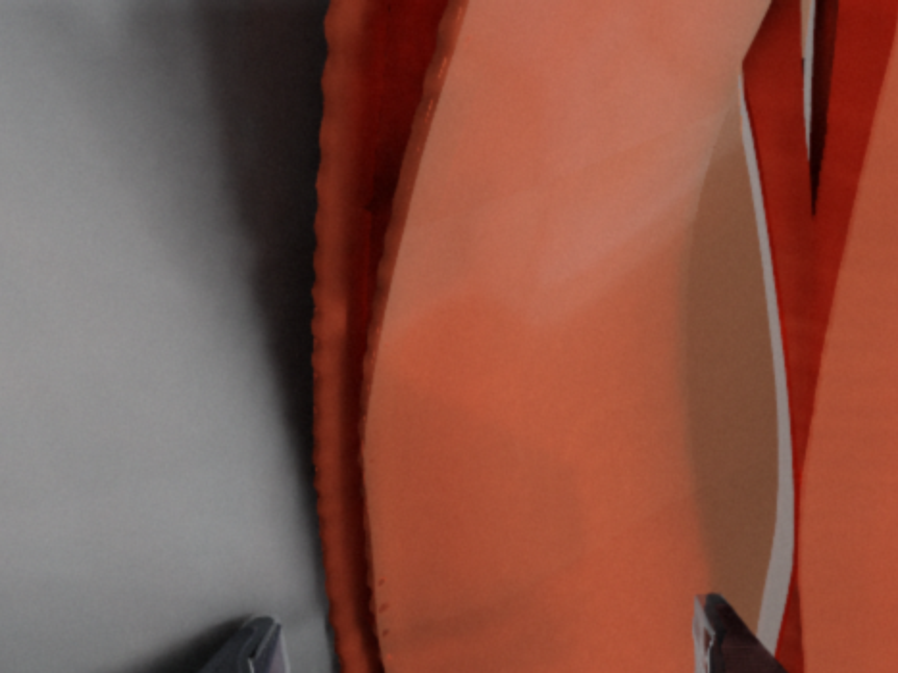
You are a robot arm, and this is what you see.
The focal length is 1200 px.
How big is the sideways gap from the hand to the point at (262, 95), and which way, in cm? Answer in a sentence.
Answer:
The horizontal offset in the image from the tool tip to the point at (262, 95) is 1.6 centimetres left.
To reach the point at (297, 85), how far do I go left or right, up or down, forward or back, in cm? Answer in a sentence.
Answer:
Relative to the gripper's fingertips, the point at (297, 85) is positioned 1.4 centimetres left, 4.9 centimetres up and 1.3 centimetres forward.
Could you estimate how far the point at (262, 95) is from the camera, in cm? Answer in a sentence.
Answer:
Seen from the camera, the point at (262, 95) lies at a depth of 9.1 centimetres.
